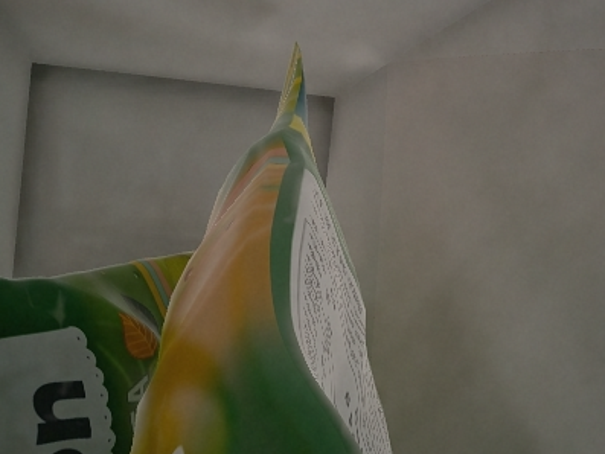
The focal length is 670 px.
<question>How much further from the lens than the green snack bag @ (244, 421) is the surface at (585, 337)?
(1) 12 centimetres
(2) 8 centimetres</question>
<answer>2</answer>
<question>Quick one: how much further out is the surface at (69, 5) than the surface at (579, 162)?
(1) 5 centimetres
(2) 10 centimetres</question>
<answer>1</answer>
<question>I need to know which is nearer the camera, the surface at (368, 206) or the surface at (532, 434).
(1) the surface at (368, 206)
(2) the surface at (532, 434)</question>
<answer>2</answer>
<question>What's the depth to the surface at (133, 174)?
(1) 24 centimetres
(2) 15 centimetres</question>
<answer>1</answer>
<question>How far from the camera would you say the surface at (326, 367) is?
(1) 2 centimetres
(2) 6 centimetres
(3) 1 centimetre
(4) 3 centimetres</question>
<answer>2</answer>
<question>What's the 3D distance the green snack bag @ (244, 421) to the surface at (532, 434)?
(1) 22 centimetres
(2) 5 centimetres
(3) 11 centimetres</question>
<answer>3</answer>
